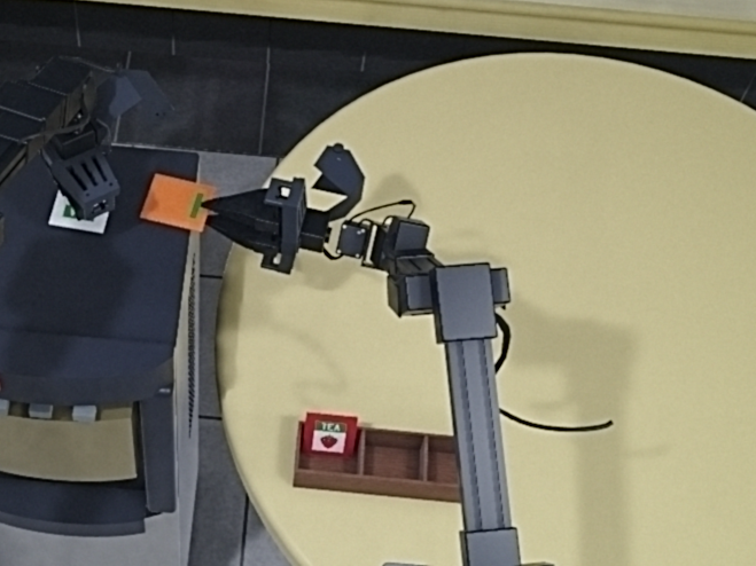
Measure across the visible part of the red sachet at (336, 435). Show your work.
True span ~ 6.4 cm
Edge pixels: (304, 432), (355, 437)
Span in the image = sqrt((355 - 304)**2 + (437 - 432)**2) = 51 px
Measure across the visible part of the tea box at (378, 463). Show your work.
True span ~ 8.4 cm
Edge pixels: (375, 495), (382, 428)
Span in the image = sqrt((382 - 375)**2 + (495 - 428)**2) = 67 px
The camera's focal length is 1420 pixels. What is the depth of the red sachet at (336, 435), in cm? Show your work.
Distance = focal length * true span / span in the image = 1420 * 6.4 / 51 = 178.2 cm
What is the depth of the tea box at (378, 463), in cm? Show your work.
Distance = focal length * true span / span in the image = 1420 * 8.4 / 67 = 178.0 cm
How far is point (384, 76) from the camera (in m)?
3.059
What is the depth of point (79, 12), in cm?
296.9
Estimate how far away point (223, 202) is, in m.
1.658
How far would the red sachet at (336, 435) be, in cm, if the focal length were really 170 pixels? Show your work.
Distance = focal length * true span / span in the image = 170 * 6.4 / 51 = 21.3 cm
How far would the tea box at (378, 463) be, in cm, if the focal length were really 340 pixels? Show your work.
Distance = focal length * true span / span in the image = 340 * 8.4 / 67 = 42.6 cm
